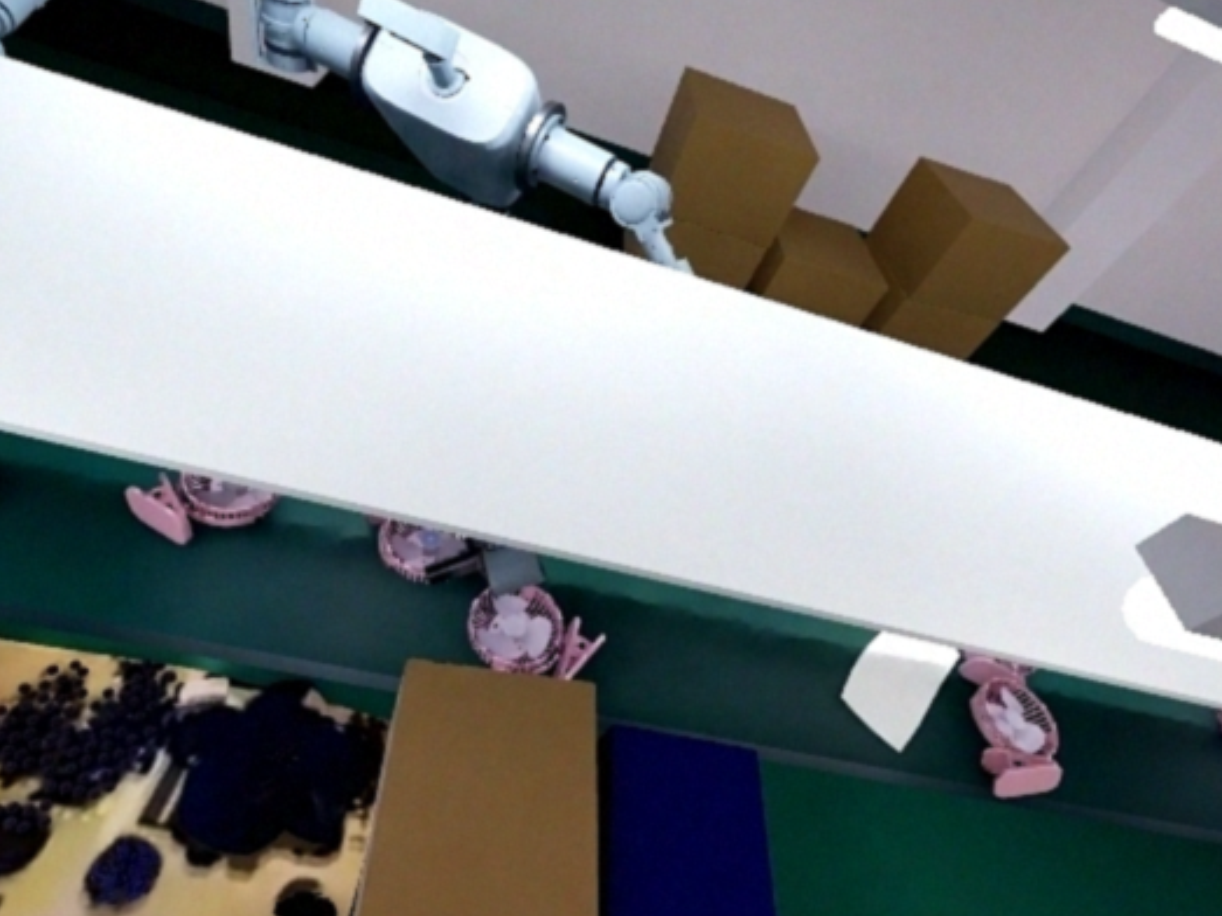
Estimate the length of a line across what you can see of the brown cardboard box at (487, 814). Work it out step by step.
Physical size ≈ 25.1 cm
Edge pixels: (374, 810), (597, 819)
Size in the image = √((597 - 374)² + (819 - 810)²) = 223 px
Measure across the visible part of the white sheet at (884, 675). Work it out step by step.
Physical size ≈ 16.8 cm
Edge pixels: (857, 659), (931, 703)
Size in the image = √((931 - 857)² + (703 - 659)²) = 86 px
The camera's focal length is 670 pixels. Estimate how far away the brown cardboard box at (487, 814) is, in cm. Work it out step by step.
Distance = focal length · physical size / size in the image = 670 · 25.1 / 223 = 75.4 cm
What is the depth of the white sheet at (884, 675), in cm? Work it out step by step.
Distance = focal length · physical size / size in the image = 670 · 16.8 / 86 = 130.9 cm
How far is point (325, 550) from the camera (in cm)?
117.3
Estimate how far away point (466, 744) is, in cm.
79.4
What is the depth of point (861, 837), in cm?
112.7
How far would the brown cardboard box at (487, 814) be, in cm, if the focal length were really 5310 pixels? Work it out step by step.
Distance = focal length · physical size / size in the image = 5310 · 25.1 / 223 = 597.7 cm
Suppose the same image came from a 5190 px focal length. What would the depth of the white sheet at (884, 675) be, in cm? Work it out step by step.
Distance = focal length · physical size / size in the image = 5190 · 16.8 / 86 = 1013.9 cm
